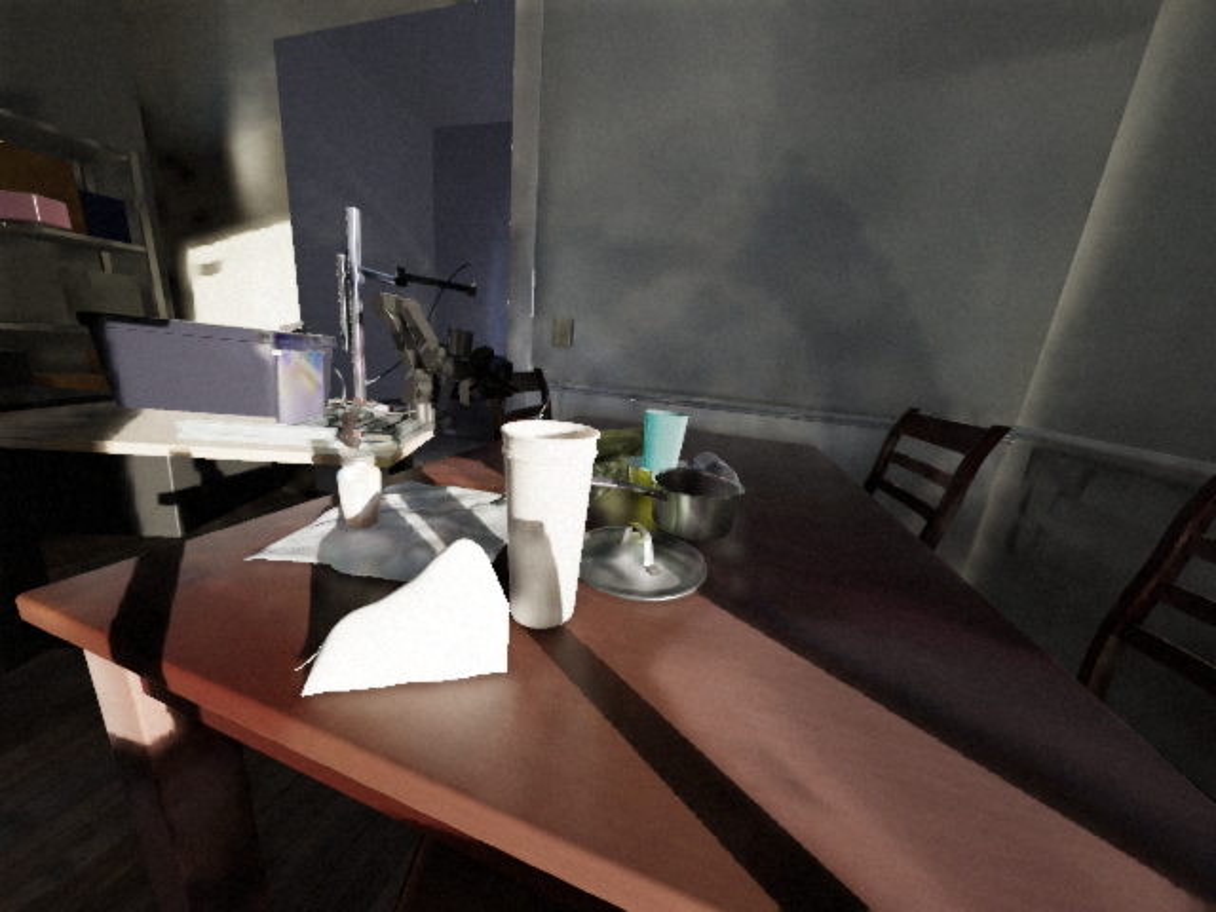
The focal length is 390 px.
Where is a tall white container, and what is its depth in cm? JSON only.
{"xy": [548, 517], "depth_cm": 35.4}
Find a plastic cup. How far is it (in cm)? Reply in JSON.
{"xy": [669, 432], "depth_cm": 75.8}
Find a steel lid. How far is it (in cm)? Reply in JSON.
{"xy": [635, 574], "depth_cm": 49.0}
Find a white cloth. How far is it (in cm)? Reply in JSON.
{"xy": [458, 643], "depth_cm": 32.3}
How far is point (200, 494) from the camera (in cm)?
96.7
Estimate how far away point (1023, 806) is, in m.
0.27
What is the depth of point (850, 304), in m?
1.40
